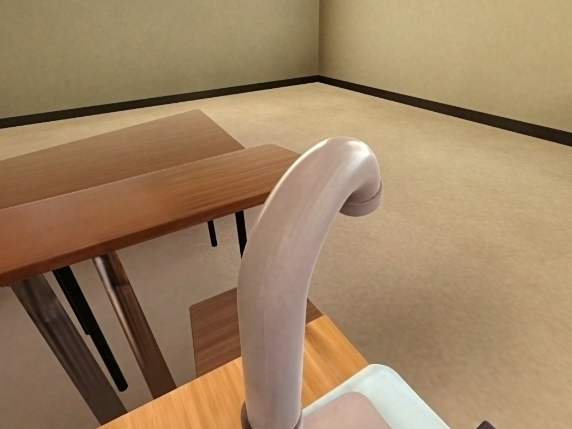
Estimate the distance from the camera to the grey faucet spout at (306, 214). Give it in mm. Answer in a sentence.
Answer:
In camera coordinates, the grey faucet spout at (306, 214) has a depth of 86mm.
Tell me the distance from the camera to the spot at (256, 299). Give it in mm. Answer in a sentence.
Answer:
From the viewpoint of this photo, the spot at (256, 299) is 85mm away.
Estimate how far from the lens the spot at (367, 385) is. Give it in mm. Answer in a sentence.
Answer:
The picture puts the spot at (367, 385) at a depth of 204mm.
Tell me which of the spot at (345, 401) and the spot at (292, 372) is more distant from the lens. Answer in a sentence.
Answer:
Checking the spot at (345, 401) against the spot at (292, 372), the farther from the camera turns out to be the spot at (345, 401).
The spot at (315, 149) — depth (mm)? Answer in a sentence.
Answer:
Looking through the camera, the spot at (315, 149) is about 100mm away.
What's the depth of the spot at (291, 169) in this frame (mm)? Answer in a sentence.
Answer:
The distance between the lens and the spot at (291, 169) is 95mm.
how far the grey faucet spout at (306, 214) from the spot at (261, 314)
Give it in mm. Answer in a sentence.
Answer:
The spot at (261, 314) lies at a distance from the grey faucet spout at (306, 214) of about 28mm.
